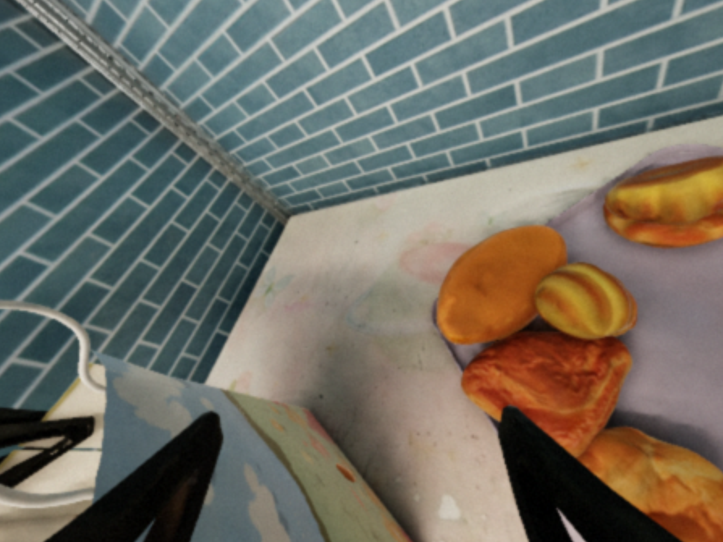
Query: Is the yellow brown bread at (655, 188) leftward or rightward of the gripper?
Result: Right.
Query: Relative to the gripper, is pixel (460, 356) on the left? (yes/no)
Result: No.
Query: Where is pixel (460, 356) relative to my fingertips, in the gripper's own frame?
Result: Right by 4.4 inches / down by 5.8 inches / forward by 7.3 inches.
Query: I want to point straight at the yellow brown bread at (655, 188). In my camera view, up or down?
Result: Up.
